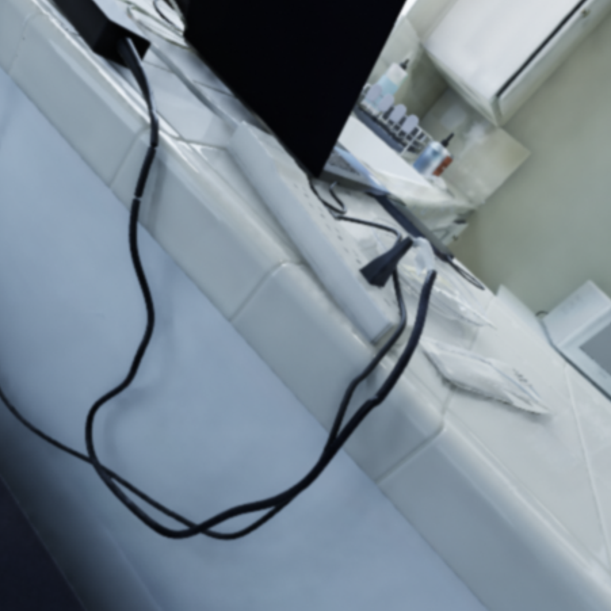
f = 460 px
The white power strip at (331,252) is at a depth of 357mm.
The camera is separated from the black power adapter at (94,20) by 396mm.
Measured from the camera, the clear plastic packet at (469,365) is 407mm away.
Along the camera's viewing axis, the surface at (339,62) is 493mm out.
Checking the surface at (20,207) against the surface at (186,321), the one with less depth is the surface at (186,321).
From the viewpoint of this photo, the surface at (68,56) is 373mm away.
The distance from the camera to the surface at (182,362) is 400mm.
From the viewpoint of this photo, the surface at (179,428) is 414mm away.
